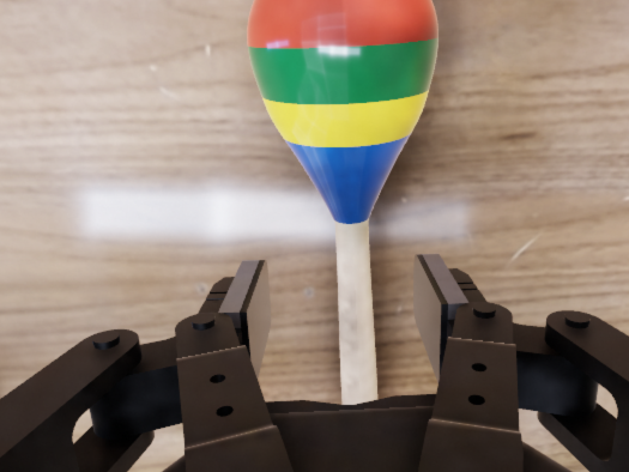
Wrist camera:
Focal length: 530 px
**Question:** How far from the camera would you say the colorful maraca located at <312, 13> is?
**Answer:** It's roughly 14.4 cm from the lens.

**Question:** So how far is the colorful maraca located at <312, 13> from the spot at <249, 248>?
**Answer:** Estimated: 10.7 cm.

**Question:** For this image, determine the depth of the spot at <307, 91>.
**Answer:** About 15.4 cm from the camera.

